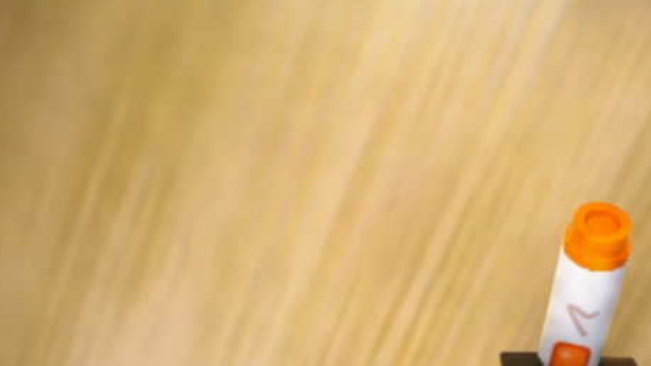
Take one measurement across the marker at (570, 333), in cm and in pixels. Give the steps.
Real span ≈ 1.0 cm
Endpoints: (543, 327), (605, 342)
Apparent span = √((605 - 543)² + (342 - 327)²) = 64 px
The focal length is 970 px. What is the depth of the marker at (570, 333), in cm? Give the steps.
Distance from the camera = focal length · real span / apparent span = 970 · 1.0 / 64 = 15.2 cm
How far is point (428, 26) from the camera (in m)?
0.240
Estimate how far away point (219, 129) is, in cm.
25.0
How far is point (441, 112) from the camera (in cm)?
24.7
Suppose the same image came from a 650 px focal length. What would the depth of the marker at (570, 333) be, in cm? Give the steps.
Distance from the camera = focal length · real span / apparent span = 650 · 1.0 / 64 = 10.2 cm
